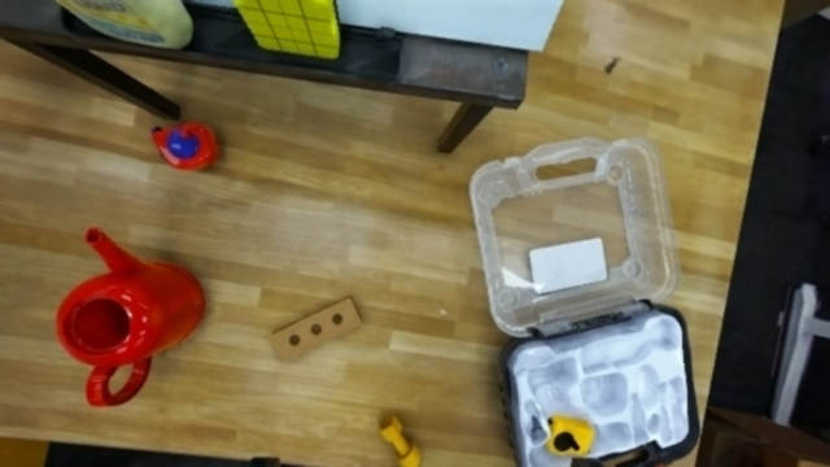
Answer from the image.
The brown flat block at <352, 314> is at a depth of 39.1 cm.
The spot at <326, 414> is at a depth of 39.8 cm.
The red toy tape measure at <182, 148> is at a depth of 34.0 cm.
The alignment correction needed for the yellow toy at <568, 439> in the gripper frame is 21.0 cm right and 28.1 cm down.
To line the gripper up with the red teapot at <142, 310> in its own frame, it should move 28.0 cm left and 5.4 cm down.
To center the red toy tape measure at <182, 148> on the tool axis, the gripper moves 27.7 cm left and 10.7 cm up.
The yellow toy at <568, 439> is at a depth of 40.1 cm.
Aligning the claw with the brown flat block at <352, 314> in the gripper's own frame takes 8.8 cm left and 10.8 cm down.
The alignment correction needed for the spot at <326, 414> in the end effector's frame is 12.6 cm left and 24.5 cm down.
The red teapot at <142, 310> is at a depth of 29.3 cm.
